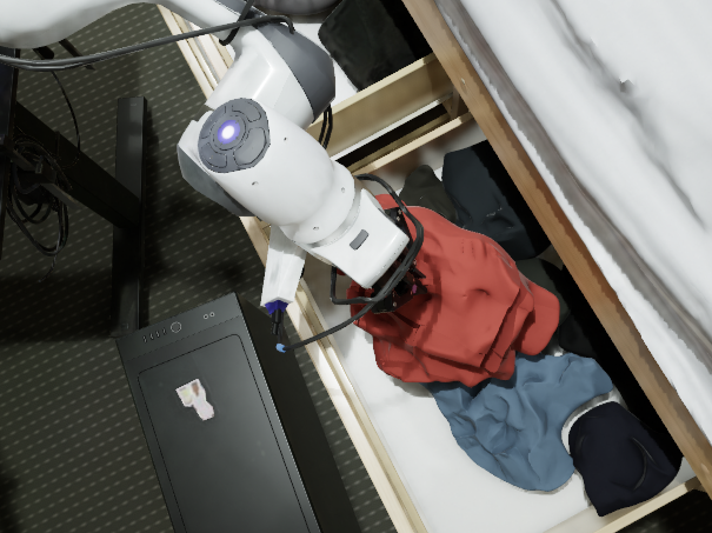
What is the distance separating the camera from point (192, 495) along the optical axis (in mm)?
1132

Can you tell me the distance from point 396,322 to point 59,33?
20.78 inches

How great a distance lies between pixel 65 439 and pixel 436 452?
1.053 m

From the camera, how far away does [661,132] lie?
1.669 feet

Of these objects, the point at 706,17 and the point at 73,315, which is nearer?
the point at 706,17

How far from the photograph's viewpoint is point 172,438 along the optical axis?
45.57 inches

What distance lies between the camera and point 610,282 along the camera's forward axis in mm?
665

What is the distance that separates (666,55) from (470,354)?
42.3cm

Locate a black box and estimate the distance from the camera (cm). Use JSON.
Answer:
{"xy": [271, 457], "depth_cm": 113.5}

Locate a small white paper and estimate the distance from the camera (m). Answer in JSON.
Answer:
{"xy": [194, 393], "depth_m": 1.167}

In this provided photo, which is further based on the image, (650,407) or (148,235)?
(148,235)

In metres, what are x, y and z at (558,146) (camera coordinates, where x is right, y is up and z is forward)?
(0.178, 0.106, 0.590)

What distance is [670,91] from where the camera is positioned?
0.499 m

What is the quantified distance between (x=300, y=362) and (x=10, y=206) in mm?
783

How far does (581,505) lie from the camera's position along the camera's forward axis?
98.5cm

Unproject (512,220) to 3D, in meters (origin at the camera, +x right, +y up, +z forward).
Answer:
(0.223, 0.066, 0.956)

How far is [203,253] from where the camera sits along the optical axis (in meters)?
1.724

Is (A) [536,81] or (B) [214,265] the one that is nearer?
(A) [536,81]

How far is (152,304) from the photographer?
1.705 m
